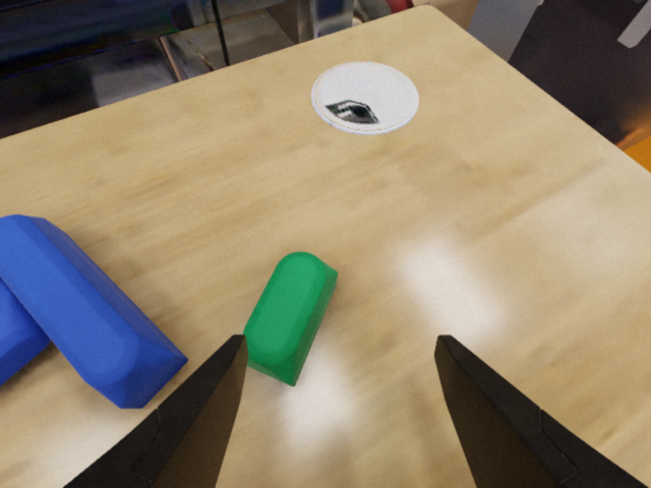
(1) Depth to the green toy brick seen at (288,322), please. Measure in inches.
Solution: 6 in
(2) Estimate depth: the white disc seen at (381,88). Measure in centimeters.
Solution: 28 cm
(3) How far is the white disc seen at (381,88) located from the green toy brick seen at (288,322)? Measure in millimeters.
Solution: 227 mm
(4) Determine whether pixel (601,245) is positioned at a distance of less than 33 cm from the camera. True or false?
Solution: true
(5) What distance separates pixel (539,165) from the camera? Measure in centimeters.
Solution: 24 cm
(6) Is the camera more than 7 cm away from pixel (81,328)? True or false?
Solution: true
